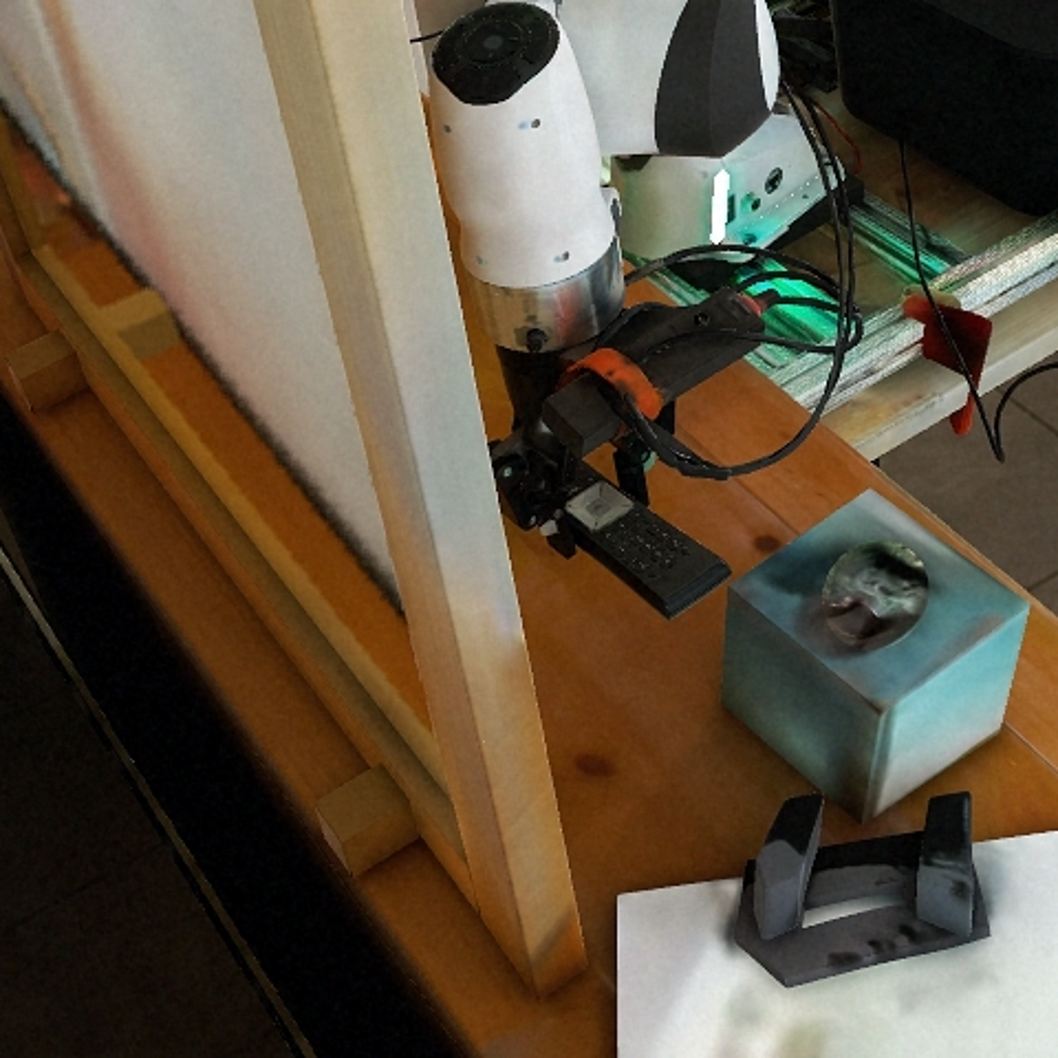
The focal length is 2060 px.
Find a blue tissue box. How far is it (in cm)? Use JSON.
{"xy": [836, 655], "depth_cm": 122.1}
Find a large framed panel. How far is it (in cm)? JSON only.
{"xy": [283, 159], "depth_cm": 95.9}
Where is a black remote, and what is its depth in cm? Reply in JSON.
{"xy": [684, 563], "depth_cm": 124.3}
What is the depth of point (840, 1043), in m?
1.167
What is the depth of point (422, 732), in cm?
127.2
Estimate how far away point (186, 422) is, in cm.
150.2
